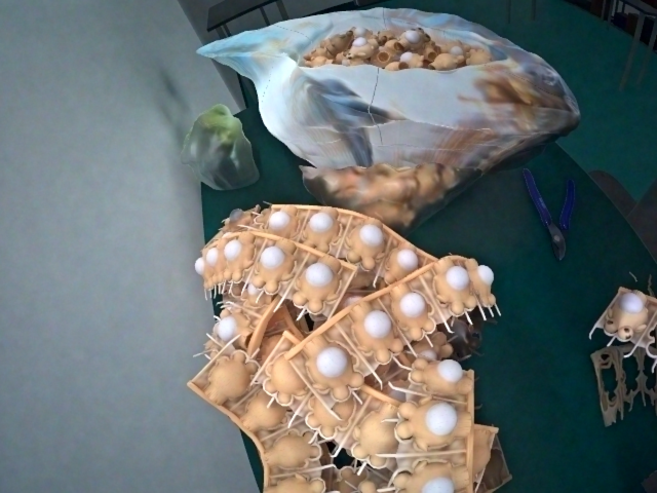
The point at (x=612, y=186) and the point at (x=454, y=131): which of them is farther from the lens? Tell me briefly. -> That's the point at (x=612, y=186).
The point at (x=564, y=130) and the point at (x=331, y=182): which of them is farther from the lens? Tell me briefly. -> That's the point at (x=331, y=182).
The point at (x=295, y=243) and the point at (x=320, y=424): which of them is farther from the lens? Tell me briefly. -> That's the point at (x=295, y=243).
